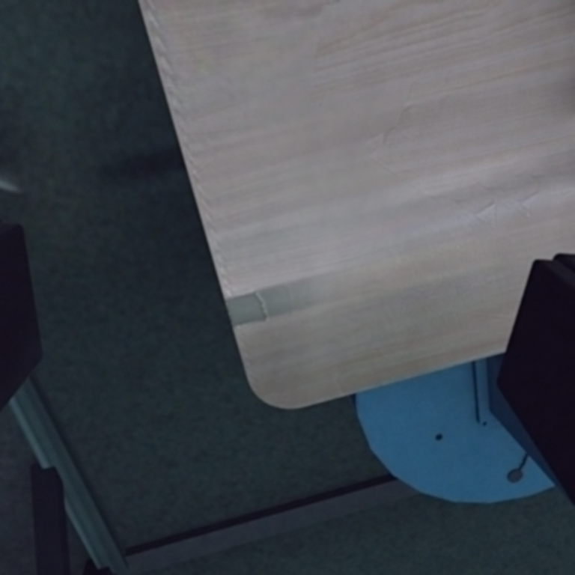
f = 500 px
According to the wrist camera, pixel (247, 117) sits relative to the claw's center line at 0.1 inches up.
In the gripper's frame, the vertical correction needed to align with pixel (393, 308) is 4.9 inches down.
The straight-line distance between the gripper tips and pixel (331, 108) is 9.6 inches.
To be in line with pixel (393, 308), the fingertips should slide 3.0 inches to the right.
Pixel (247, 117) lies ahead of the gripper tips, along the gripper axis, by 9.2 inches.
